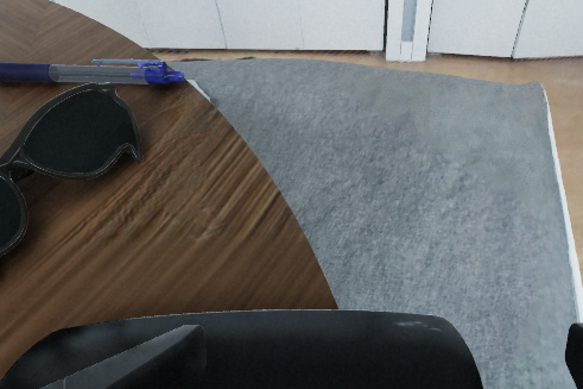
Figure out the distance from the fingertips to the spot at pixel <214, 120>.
approximately 8.1 inches
